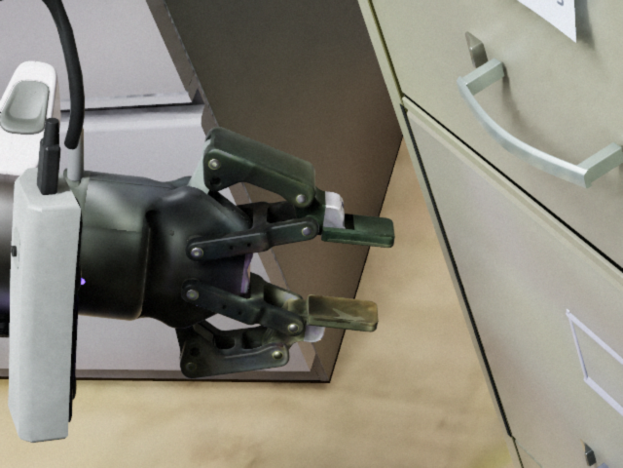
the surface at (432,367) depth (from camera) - 1.36m.
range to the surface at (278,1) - 1.29m.
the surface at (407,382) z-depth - 1.35m.
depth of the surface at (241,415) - 1.38m.
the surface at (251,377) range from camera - 1.40m.
